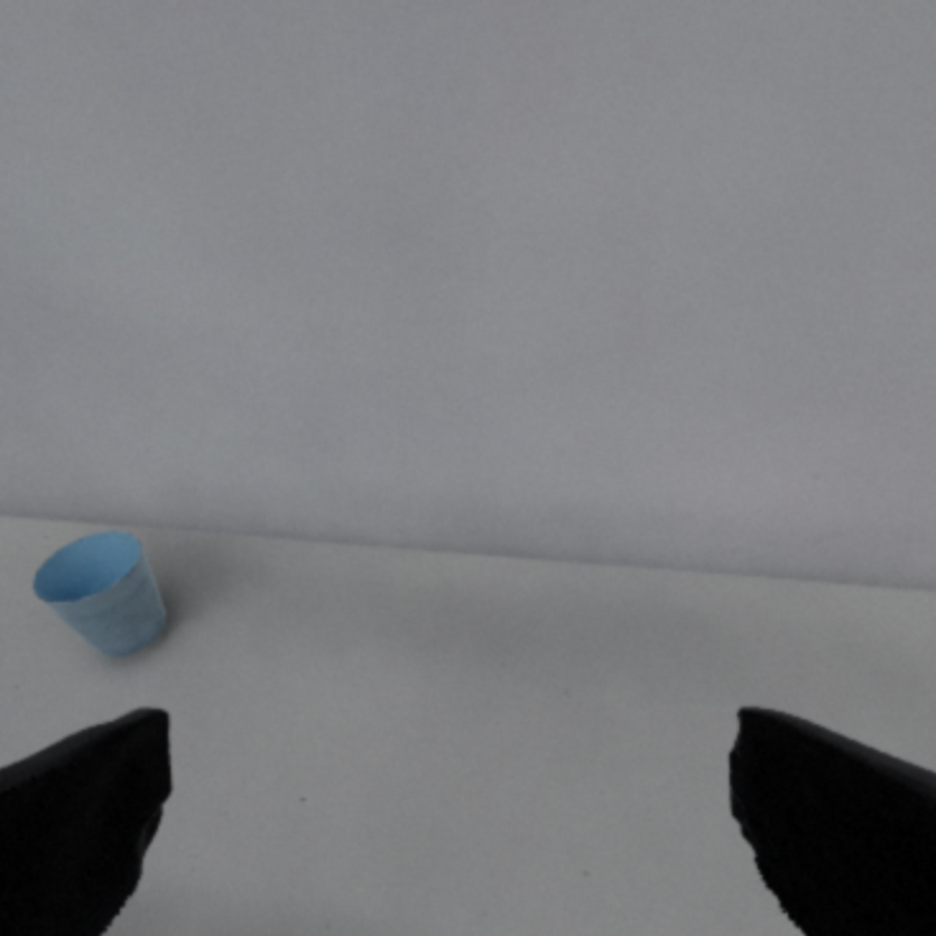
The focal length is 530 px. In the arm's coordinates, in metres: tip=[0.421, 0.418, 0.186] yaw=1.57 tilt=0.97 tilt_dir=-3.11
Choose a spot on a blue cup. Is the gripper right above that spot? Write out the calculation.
Blue cup: at (80, 572)
Going straight down, the gripper lands: below the picture
Offset right in the picture: about -0.305 m
Offset up in the picture: about 0.253 m
Picture right, in the arm's axes = (cos(yaw), sin(yaw)) = (cos(1.57), sin(1.57)) = (0.001, 1.000)
Picture up, in the arm's axes = (-sin(yaw), cos(yaw)) = (-1.000, 0.001)
Move = offset right * picture right + offset up * picture up = -0.305 * (0.001, 1.000) + 0.253 * (-1.000, 0.001) = (-0.253, -0.305) m
Goal = tip + move = (0.421, 0.418) + (-0.253, -0.305) = (0.168, 0.113) m
Distance to move = sqrt((-0.253)^2 + (-0.305)^2) = 0.396 m
Lined up (within 0.02 m)? 0.396 >= 0.02, so no
